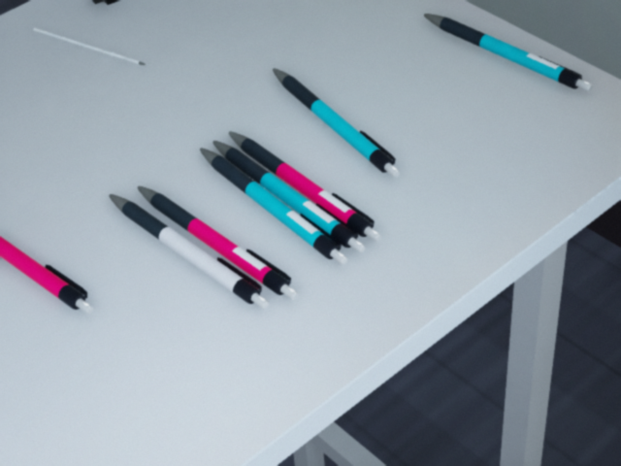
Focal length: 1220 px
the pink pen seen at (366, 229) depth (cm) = 73
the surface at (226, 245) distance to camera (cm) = 72
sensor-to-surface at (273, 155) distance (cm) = 78
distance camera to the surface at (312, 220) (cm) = 74
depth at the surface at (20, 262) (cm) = 72
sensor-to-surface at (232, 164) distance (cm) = 77
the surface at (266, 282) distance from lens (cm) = 70
